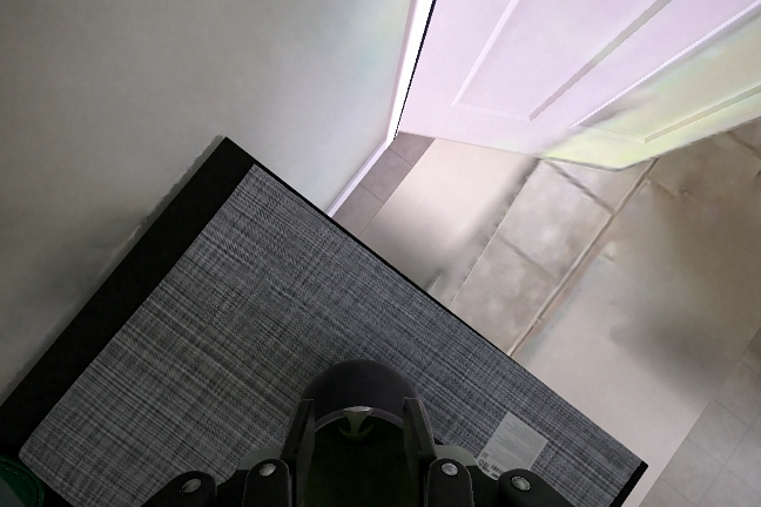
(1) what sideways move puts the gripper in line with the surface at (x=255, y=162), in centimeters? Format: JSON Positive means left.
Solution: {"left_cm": 10.1}
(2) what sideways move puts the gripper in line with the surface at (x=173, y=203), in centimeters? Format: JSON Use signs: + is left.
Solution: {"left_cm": 17.7}
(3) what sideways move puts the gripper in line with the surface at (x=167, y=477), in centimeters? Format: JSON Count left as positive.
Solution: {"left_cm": 17.3}
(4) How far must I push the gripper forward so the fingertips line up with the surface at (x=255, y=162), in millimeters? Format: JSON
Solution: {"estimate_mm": 178}
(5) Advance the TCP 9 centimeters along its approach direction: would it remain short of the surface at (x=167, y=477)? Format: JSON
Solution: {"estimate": true}
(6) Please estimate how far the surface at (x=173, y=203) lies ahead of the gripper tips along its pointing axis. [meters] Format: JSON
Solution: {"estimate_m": 0.170}
